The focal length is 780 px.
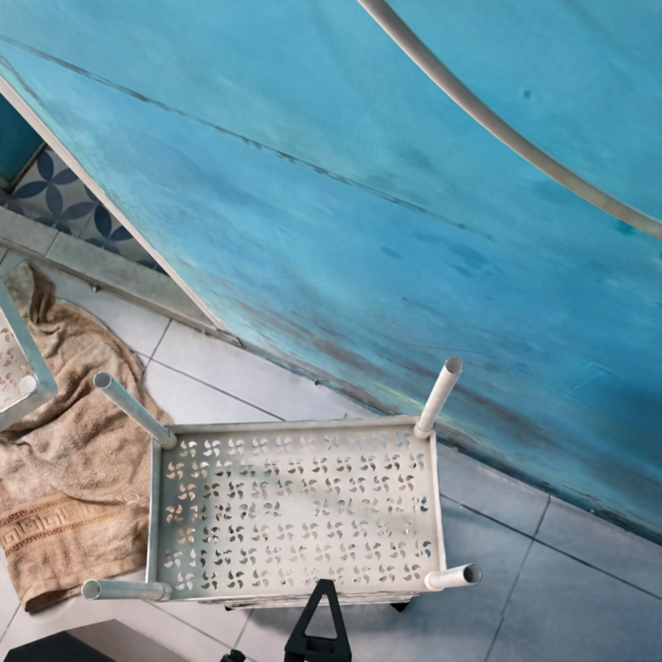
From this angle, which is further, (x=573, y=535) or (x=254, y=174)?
(x=573, y=535)

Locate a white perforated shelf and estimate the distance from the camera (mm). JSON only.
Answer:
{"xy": [36, 392], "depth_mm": 814}

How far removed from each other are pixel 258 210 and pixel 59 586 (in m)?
1.042

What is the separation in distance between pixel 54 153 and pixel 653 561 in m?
1.434

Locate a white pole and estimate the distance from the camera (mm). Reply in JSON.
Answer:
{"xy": [455, 576], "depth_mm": 638}

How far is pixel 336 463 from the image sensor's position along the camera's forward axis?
2.934ft

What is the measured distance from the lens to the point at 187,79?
1.581ft

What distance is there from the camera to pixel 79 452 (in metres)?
1.467

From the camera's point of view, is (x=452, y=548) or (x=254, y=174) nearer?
(x=254, y=174)

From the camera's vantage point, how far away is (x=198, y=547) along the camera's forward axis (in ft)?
2.836

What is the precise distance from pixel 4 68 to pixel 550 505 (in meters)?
1.121

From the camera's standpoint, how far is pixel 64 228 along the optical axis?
1.625 m

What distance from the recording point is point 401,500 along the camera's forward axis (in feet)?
3.727

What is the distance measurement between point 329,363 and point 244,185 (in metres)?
0.656

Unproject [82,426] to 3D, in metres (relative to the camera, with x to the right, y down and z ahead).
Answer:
(-0.472, 0.181, 1.472)

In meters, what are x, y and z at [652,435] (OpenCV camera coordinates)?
(0.312, 0.102, 0.752)

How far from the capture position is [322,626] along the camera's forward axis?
1364 mm

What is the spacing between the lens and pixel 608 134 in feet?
1.098

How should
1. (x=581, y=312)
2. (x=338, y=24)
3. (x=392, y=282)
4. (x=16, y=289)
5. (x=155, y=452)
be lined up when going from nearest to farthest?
(x=338, y=24)
(x=581, y=312)
(x=392, y=282)
(x=155, y=452)
(x=16, y=289)
